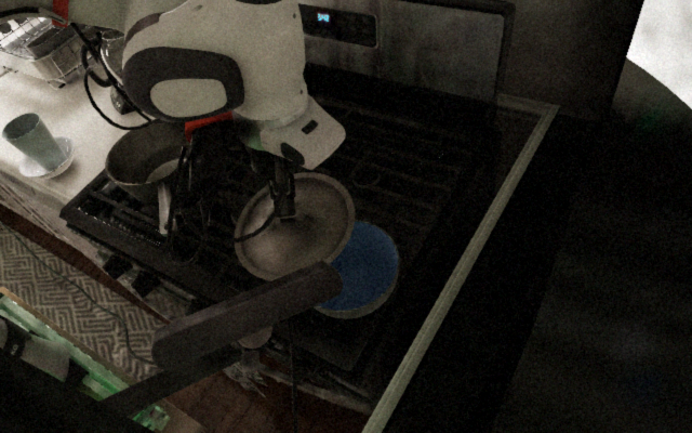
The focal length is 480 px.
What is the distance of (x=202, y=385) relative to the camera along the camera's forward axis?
1.742 m

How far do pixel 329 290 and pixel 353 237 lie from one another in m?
0.395

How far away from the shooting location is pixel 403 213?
37.02 inches

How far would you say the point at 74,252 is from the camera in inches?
88.38

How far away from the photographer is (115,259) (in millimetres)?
1038

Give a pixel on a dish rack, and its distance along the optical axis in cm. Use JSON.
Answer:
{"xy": [50, 64], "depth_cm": 132.6}

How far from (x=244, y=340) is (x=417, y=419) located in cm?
36.9

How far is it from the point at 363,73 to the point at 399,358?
1.928 feet

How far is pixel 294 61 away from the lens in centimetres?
47.2

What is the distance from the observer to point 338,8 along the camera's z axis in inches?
37.55

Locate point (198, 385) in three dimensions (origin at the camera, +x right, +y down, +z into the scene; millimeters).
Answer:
(-535, 614, 1745)

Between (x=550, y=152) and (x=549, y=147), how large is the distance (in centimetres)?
1.2

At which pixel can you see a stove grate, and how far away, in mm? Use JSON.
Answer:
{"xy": [71, 208], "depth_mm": 1040}

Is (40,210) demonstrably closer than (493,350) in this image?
No

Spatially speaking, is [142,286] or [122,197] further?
[122,197]

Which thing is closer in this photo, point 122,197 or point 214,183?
point 214,183

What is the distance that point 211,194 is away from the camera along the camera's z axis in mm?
519

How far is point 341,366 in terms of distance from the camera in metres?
0.731

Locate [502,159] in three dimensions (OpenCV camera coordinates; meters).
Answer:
(0.392, -0.142, 1.206)

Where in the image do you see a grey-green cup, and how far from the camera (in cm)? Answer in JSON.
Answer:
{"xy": [35, 139], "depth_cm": 108.5}
